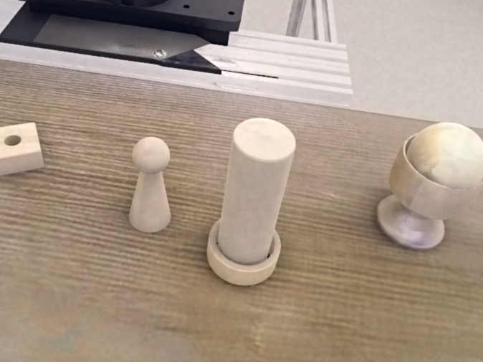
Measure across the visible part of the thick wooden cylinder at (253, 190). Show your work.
True size ≈ 2.8 cm
Opposite edges: (225, 184), (282, 198)
Size in the image = √((282 - 225)² + (198 - 184)²) = 59 px
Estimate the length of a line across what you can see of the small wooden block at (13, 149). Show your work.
True size ≈ 3.1 cm
Opposite edges: (9, 126), (18, 172)
Size in the image = √((18 - 9)² + (172 - 126)²) = 47 px
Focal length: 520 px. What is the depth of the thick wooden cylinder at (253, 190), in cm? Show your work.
Distance = focal length × true size / size in the image = 520 × 2.8 / 59 = 24.7 cm
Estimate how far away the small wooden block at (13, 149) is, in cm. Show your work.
Distance = focal length × true size / size in the image = 520 × 3.1 / 47 = 34.3 cm
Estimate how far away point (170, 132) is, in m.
0.37
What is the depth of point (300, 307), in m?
0.28
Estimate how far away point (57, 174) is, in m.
0.33
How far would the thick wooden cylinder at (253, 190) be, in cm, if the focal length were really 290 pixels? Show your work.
Distance = focal length × true size / size in the image = 290 × 2.8 / 59 = 13.8 cm
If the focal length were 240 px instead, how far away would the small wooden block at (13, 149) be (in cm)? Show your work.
Distance = focal length × true size / size in the image = 240 × 3.1 / 47 = 15.8 cm
